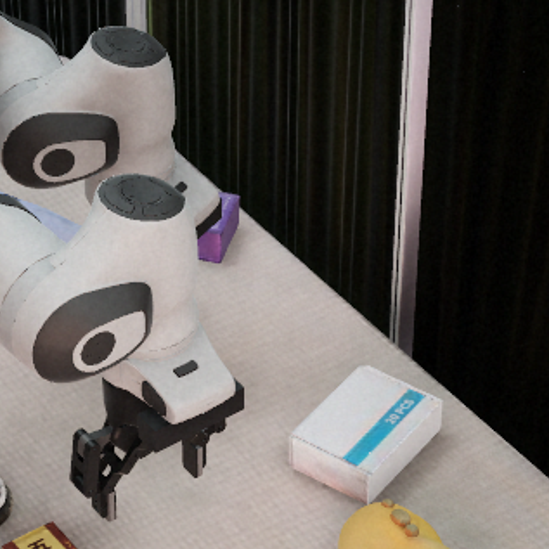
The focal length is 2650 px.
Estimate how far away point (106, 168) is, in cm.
248.0
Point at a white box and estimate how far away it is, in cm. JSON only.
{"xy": [326, 447], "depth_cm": 252.2}
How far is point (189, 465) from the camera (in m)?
2.342
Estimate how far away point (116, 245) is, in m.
2.068
